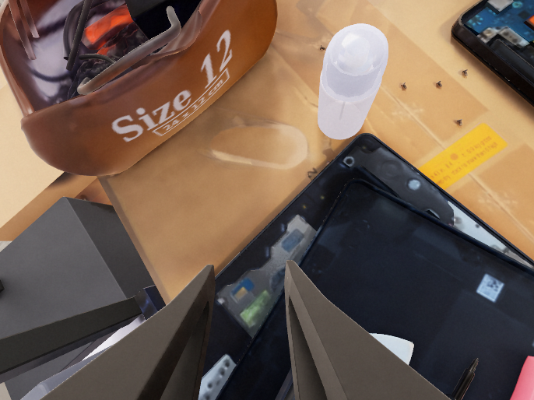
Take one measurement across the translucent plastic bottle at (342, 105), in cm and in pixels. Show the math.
True span ≈ 3.7 cm
Opposite edges: (318, 103), (368, 109)
Span in pixels = √((368 - 318)² + (109 - 103)²) = 50 px
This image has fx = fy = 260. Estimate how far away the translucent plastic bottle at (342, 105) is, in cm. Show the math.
Distance from the camera = focal length · true span / span in pixels = 260 · 3.7 / 50 = 19.2 cm
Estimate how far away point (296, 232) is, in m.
0.217
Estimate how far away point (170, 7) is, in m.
0.159
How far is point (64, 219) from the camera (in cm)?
66.1
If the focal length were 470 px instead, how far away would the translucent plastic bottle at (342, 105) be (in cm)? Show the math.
Distance from the camera = focal length · true span / span in pixels = 470 · 3.7 / 50 = 34.8 cm
